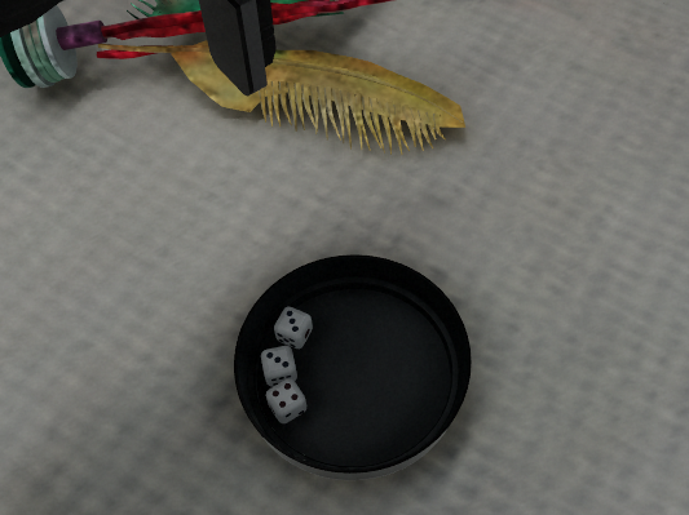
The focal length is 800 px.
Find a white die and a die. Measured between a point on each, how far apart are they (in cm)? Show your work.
White die: pixel (295, 334), depth ≈ 28.7 cm
Die: pixel (285, 409), depth ≈ 27.3 cm
Gap across the image ≈ 2.4 cm
Depth gap = 28.7 - 27.3 = 1.4 cm
Straight-line distance = √(gap across the image² + depth gap²) = √(2.4² + 1.4²) = 2.8 cm
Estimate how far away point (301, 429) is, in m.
0.281
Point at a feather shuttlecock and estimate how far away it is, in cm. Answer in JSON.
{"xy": [52, 53], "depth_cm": 33.5}
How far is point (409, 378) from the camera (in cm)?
29.3
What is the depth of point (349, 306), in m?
0.307
